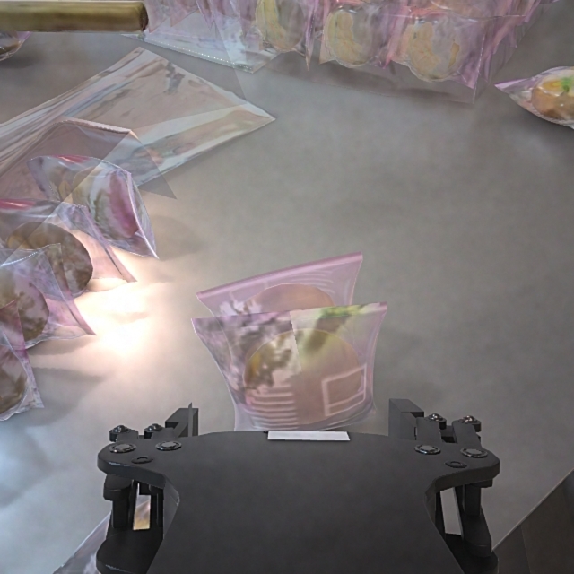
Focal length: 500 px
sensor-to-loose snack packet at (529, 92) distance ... 405 millimetres
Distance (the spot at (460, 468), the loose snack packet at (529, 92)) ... 393 millimetres
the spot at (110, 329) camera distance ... 302 millimetres
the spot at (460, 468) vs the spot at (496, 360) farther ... the spot at (496, 360)
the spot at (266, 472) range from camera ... 101 millimetres
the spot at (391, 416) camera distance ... 180 millimetres
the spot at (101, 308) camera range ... 314 millimetres
